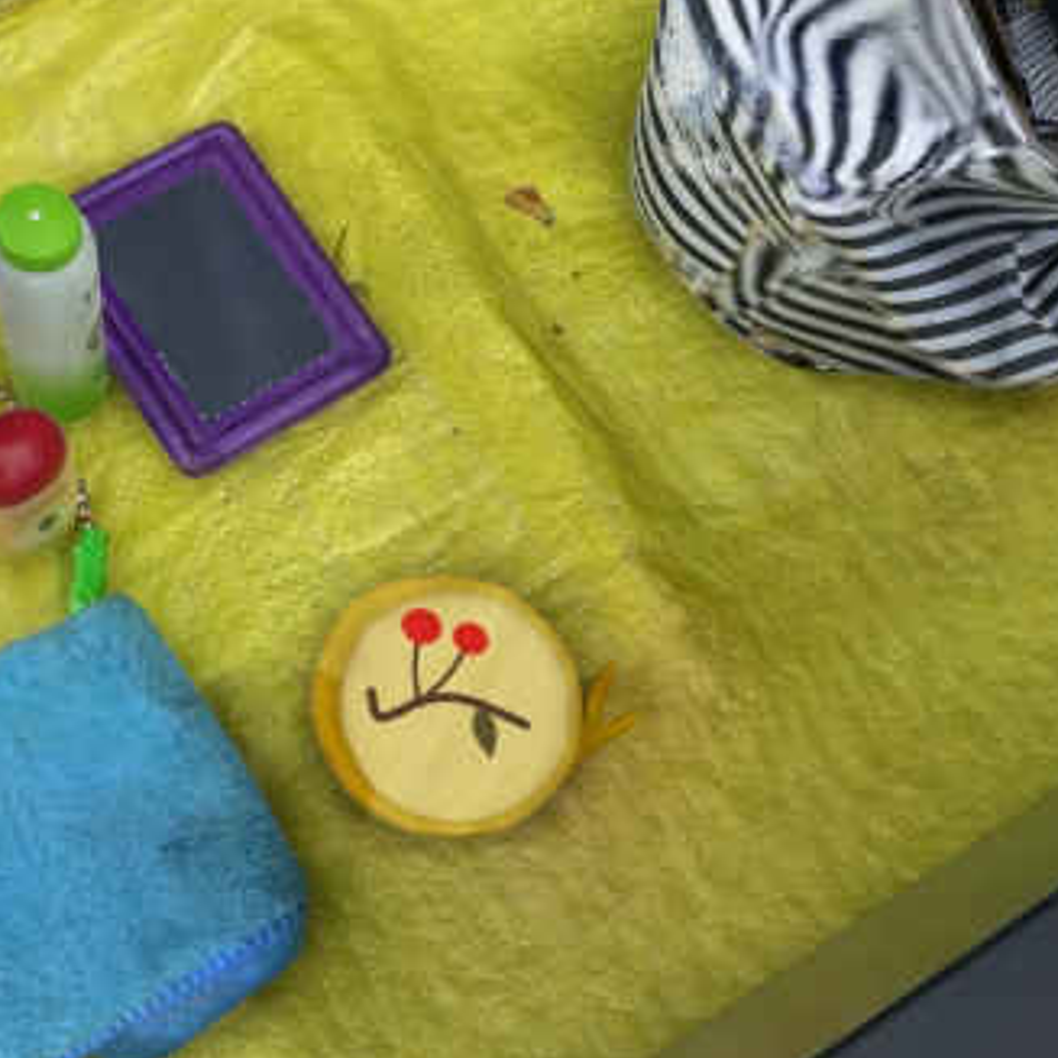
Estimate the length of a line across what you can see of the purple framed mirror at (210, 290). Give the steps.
Real span ~ 11.9 cm
Opposite edges: (135, 161), (290, 428)
Apparent span = sqrt((290 - 135)**2 + (428 - 161)**2) = 309 px
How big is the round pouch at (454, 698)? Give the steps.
Real span ~ 9.6 cm
Opposite edges: (362, 594), (546, 800)
Apparent span = sqrt((546 - 362)**2 + (800 - 594)**2) = 276 px
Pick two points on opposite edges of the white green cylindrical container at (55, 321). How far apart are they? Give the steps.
Real span ~ 3.3 cm
Opposite edges: (0, 329), (103, 315)
Apparent span = sqrt((103 - 0)**2 + (329 - 315)**2) = 104 px
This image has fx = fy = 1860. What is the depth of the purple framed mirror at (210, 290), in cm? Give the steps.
Depth = focal length * real span / apparent span = 1860 * 11.9 / 309 = 71.6 cm
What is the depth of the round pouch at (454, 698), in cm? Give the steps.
Depth = focal length * real span / apparent span = 1860 * 9.6 / 276 = 64.7 cm
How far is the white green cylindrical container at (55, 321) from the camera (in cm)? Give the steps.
Depth = focal length * real span / apparent span = 1860 * 3.3 / 104 = 59.0 cm
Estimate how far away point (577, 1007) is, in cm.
64.1
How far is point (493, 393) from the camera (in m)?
0.693
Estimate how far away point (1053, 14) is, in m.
0.600
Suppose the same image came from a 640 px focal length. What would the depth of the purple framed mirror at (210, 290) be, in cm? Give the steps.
Depth = focal length * real span / apparent span = 640 * 11.9 / 309 = 24.6 cm
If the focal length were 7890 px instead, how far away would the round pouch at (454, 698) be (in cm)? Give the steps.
Depth = focal length * real span / apparent span = 7890 * 9.6 / 276 = 274.4 cm
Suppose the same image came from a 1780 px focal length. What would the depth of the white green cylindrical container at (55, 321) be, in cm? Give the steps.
Depth = focal length * real span / apparent span = 1780 * 3.3 / 104 = 56.5 cm
